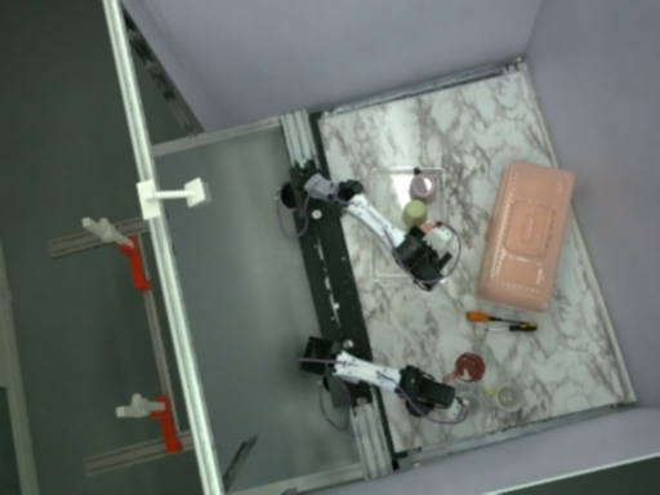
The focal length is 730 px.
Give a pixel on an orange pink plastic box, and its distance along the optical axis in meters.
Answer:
(538, 195), 2.111 meters

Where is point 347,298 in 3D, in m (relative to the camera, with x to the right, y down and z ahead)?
(0.055, 0.162, 2.311)

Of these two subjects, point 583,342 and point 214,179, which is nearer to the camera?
point 583,342

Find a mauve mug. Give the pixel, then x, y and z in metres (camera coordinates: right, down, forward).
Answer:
(428, 190), at (0.308, -0.179, 2.277)

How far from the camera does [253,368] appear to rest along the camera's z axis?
2289 mm

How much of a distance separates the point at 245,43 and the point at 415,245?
0.730 meters

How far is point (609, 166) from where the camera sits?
6.360ft

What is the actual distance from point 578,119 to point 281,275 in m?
1.014

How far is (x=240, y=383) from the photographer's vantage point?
2.282 meters

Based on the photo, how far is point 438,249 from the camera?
204.6 centimetres

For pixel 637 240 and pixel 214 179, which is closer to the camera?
pixel 637 240

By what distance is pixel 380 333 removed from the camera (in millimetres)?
2278

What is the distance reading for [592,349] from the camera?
2212mm

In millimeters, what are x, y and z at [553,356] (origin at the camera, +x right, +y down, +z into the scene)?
(681, 332, 2217)

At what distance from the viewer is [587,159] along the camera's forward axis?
82.32 inches

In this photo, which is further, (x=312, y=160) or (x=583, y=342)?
(x=312, y=160)

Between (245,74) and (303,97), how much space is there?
0.276 meters

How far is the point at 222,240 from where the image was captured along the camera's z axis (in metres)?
2.390

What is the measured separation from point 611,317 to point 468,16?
3.303 feet
